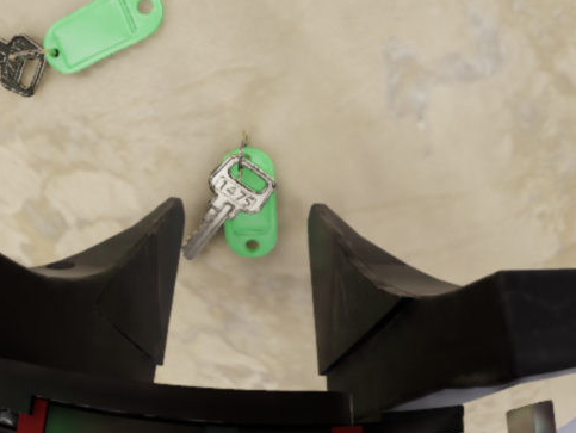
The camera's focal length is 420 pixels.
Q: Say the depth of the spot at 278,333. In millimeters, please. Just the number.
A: 205
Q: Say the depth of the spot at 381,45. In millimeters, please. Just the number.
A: 143
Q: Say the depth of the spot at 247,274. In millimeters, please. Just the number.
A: 187
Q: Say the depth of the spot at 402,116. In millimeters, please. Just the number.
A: 157
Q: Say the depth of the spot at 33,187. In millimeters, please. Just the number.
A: 160
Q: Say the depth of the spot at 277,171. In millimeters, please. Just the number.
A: 164
